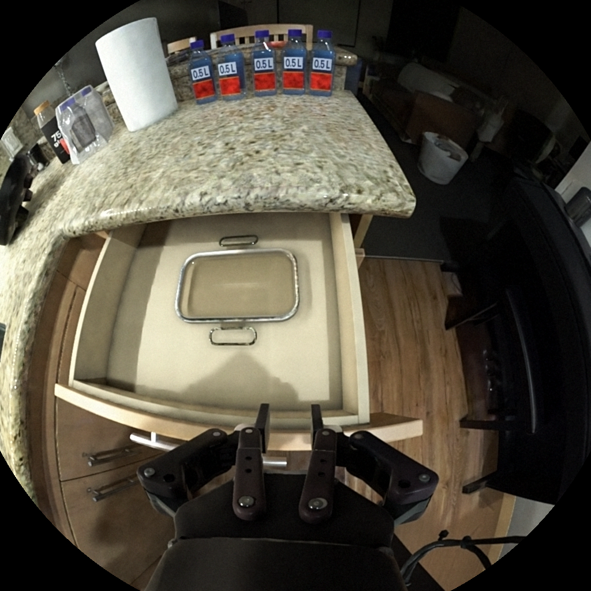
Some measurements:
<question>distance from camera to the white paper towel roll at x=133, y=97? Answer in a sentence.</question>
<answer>It's roughly 0.286 metres from the lens.</answer>
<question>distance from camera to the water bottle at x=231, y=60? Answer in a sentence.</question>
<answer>It's roughly 0.296 metres from the lens.</answer>
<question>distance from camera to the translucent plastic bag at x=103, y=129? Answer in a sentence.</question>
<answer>It's roughly 0.348 metres from the lens.</answer>
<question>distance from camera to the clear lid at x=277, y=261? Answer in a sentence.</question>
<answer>It's roughly 0.349 metres from the lens.</answer>
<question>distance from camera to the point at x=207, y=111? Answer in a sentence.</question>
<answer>It's roughly 0.372 metres from the lens.</answer>
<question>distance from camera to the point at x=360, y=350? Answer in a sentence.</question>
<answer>It's roughly 0.231 metres from the lens.</answer>
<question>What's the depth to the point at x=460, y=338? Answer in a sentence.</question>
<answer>I'd estimate 1.033 metres.</answer>
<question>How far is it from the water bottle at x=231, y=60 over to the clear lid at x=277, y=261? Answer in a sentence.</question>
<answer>The distance is about 0.471 metres.</answer>
